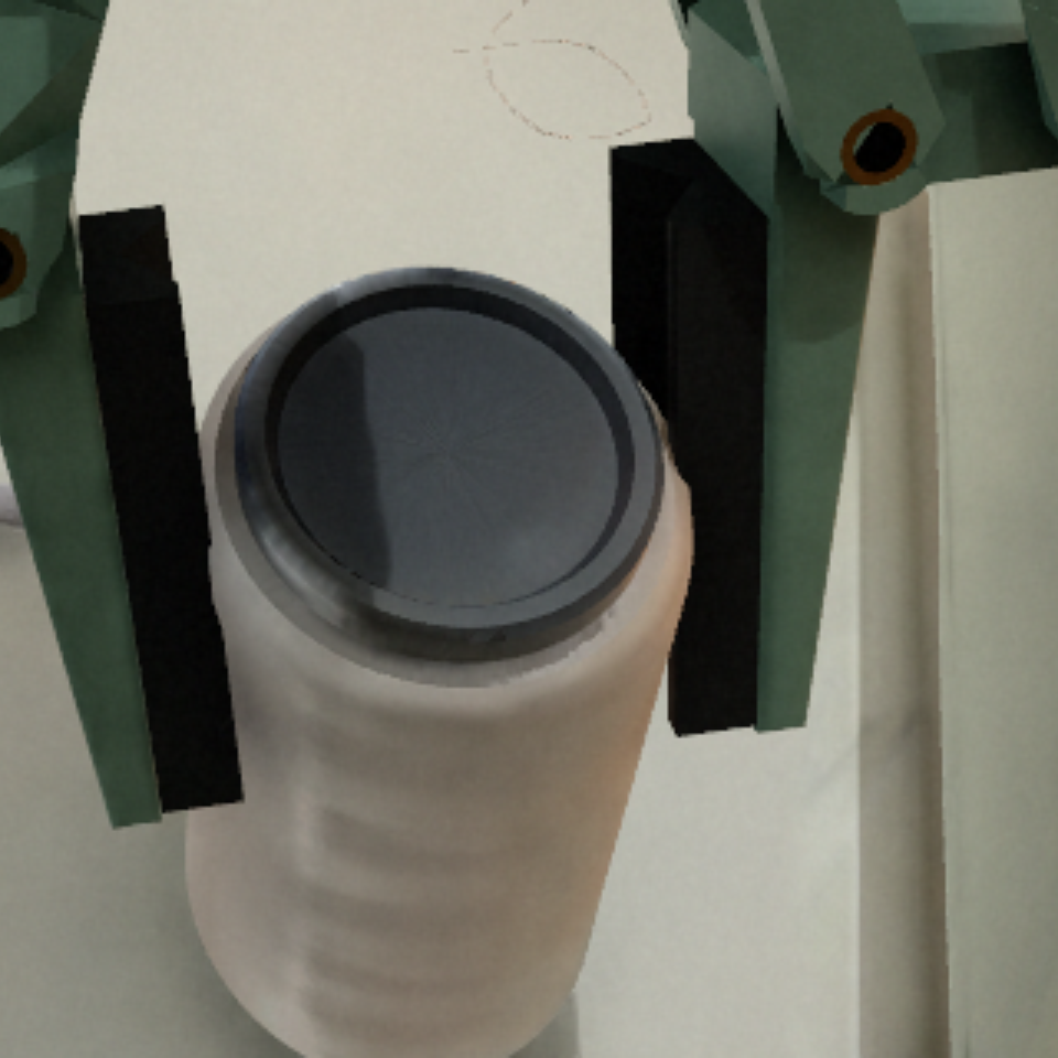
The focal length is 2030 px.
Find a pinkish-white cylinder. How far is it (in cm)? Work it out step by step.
Position in the image: (467, 705)
Endpoints: (224, 656), (664, 671)
Size in the image = sqrt((664 - 224)**2 + (671 - 656)**2) = 440 px
Real size ~ 3.7 cm
Depth = focal length * real size / size in the image = 2030 * 3.7 / 440 = 17.1 cm
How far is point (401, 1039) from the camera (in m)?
0.24
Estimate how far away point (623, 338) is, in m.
0.18
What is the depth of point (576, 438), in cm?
16.8
